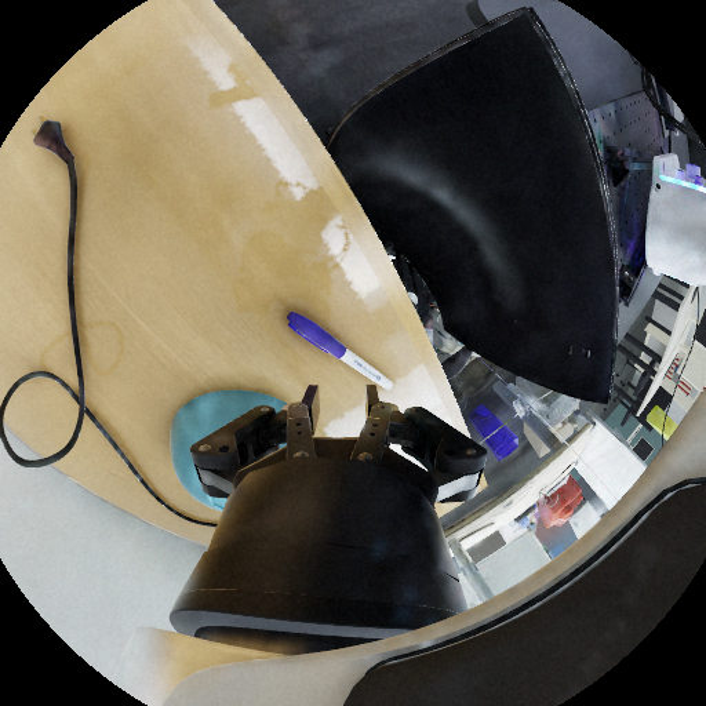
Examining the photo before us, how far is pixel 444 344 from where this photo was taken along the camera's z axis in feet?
3.78

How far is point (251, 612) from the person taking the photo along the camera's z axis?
0.03m

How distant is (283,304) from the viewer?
8.93 inches

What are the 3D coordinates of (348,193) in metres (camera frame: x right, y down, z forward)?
(-0.004, -0.123, 0.194)

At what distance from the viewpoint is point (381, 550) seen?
4.6cm

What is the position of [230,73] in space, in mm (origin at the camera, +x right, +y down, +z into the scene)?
(-87, -200, 116)

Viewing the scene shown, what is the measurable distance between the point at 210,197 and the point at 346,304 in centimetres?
14.4

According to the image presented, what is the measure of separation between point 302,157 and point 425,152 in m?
0.10

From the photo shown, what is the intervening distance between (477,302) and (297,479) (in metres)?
0.45

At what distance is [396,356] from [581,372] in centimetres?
26.8

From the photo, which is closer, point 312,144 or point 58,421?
point 312,144

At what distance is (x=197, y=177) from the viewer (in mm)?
153

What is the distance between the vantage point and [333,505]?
0.06 metres

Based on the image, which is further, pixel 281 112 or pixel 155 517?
pixel 155 517

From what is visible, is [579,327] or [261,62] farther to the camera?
[579,327]

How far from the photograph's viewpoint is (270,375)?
0.26 metres

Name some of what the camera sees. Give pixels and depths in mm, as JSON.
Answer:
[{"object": "black chair", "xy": [526, 230], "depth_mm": 212}]

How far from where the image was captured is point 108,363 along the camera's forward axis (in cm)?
19.7
